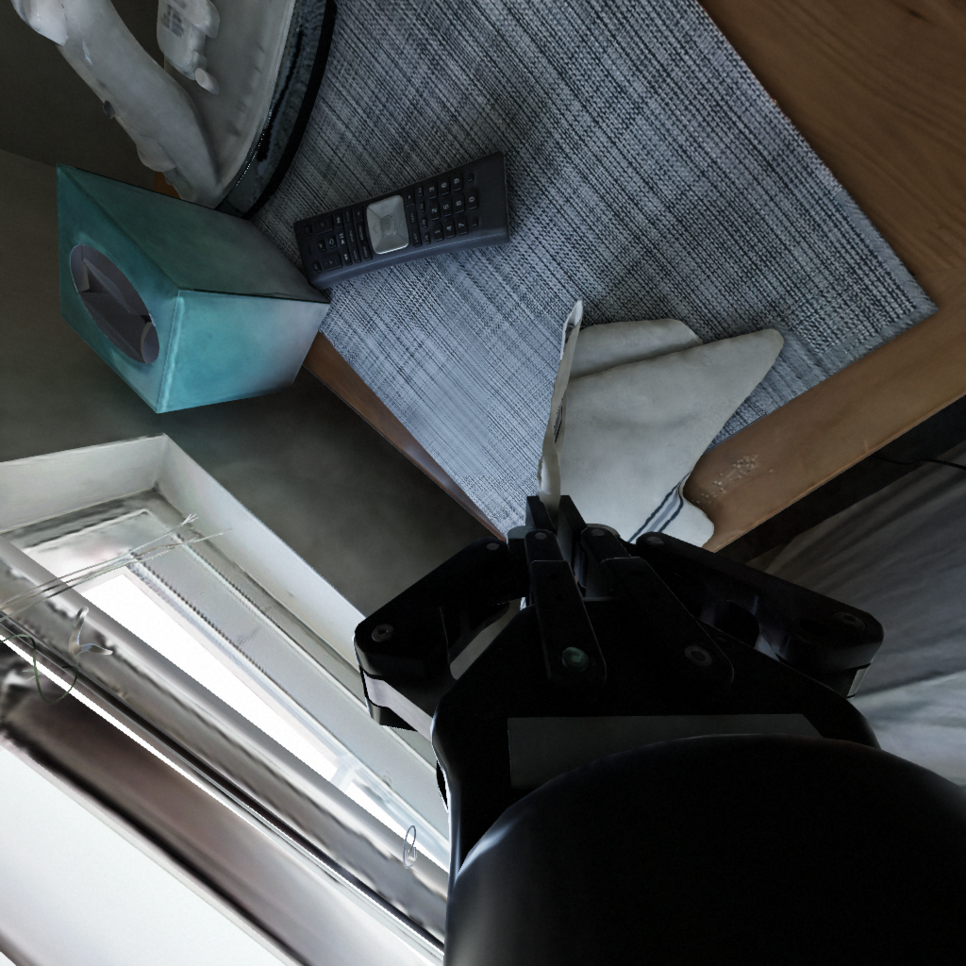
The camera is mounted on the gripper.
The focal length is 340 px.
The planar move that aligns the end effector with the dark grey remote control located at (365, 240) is 13 cm to the left and 16 cm up.
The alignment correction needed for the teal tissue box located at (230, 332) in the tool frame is 23 cm to the left and 9 cm up.
